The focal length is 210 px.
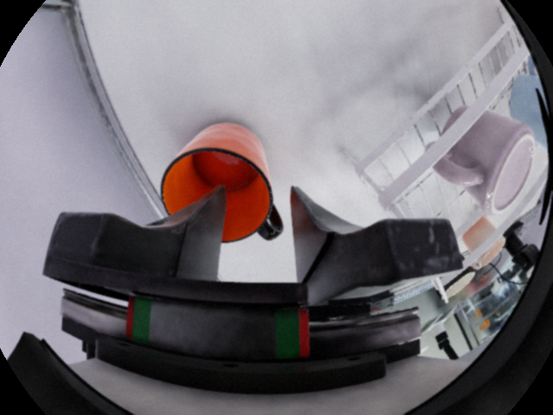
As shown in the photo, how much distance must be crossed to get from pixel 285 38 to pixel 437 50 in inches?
7.49

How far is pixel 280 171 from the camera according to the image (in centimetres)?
24.7

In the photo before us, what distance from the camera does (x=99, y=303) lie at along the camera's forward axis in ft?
0.099

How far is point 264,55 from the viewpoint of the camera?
0.169 m

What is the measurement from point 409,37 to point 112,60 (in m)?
0.325

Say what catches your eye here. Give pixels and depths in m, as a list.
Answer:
- white dish rack (389,194): 0.146 m

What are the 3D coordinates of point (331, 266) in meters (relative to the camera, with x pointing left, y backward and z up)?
(-0.019, -0.069, -0.020)

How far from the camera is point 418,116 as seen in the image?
0.522ft

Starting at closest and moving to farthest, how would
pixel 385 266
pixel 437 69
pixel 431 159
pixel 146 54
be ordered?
1. pixel 385 266
2. pixel 431 159
3. pixel 146 54
4. pixel 437 69

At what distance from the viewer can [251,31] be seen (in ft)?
0.500

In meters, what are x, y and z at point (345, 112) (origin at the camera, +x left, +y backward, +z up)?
(-0.075, -0.209, 0.103)

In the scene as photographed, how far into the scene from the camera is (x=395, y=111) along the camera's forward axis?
0.682ft

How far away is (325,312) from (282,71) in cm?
20.3

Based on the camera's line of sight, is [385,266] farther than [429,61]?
No

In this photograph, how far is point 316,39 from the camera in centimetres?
16.0

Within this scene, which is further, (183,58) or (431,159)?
(183,58)

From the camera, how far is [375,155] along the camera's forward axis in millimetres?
183

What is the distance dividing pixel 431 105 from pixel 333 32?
0.119 metres
